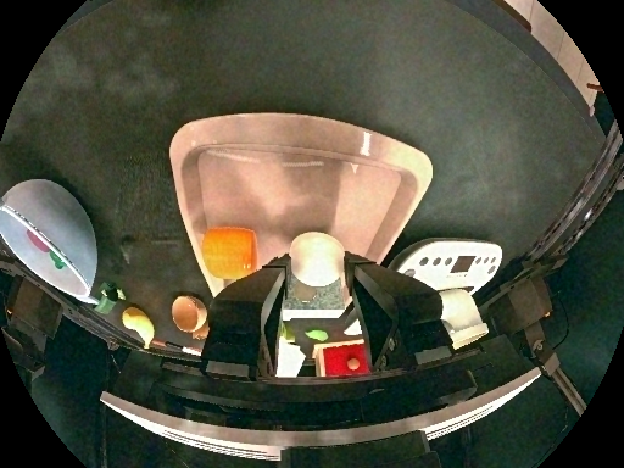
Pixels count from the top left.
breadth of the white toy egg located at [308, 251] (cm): 3.1
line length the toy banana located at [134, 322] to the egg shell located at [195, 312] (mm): 116
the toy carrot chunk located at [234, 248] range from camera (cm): 12.9
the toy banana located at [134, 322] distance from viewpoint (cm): 23.8
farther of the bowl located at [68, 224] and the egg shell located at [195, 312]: egg shell
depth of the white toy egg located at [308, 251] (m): 0.130
